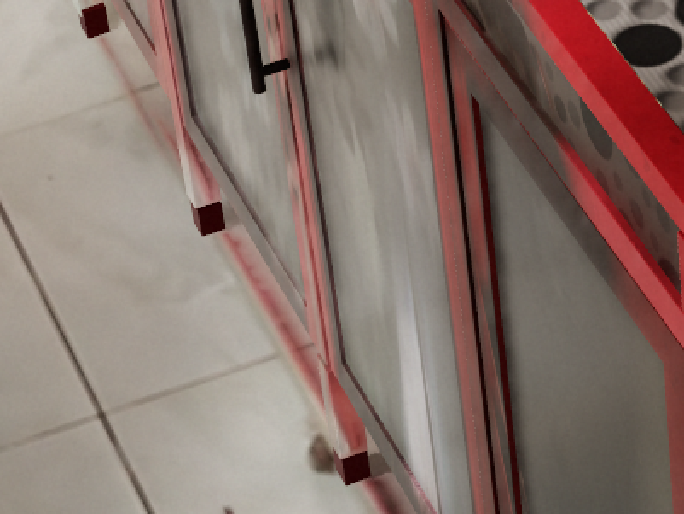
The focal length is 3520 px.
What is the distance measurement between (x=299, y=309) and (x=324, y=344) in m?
0.057

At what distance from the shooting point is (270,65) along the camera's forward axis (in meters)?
2.509

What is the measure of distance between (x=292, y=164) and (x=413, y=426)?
22.6cm

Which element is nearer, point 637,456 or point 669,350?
point 669,350

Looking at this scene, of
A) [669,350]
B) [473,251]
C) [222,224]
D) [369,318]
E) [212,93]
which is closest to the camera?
[669,350]

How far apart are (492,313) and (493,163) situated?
13.5cm

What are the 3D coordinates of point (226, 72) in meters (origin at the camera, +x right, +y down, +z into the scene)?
(-0.091, -0.145, 2.764)

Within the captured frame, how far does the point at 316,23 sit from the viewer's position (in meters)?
2.414

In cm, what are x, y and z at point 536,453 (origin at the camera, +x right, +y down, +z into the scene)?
(12.2, 12.3, 222.0)

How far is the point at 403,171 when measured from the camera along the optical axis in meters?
2.314

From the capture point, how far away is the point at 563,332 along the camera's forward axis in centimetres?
206.7

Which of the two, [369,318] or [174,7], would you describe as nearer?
[369,318]

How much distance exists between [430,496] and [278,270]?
0.312m

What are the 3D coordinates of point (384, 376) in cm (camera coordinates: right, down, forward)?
(3.1, 8.7, 257.0)

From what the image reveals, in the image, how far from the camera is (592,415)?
2.066 m

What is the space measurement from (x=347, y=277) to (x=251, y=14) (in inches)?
8.91

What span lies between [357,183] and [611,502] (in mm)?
440

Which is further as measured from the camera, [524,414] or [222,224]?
[222,224]

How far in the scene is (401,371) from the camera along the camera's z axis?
8.237 feet

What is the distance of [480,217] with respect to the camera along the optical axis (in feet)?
7.044

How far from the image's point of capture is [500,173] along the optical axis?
82.16 inches

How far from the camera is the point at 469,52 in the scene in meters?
2.050

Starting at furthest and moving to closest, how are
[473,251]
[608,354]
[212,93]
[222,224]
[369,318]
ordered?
[222,224]
[212,93]
[369,318]
[473,251]
[608,354]
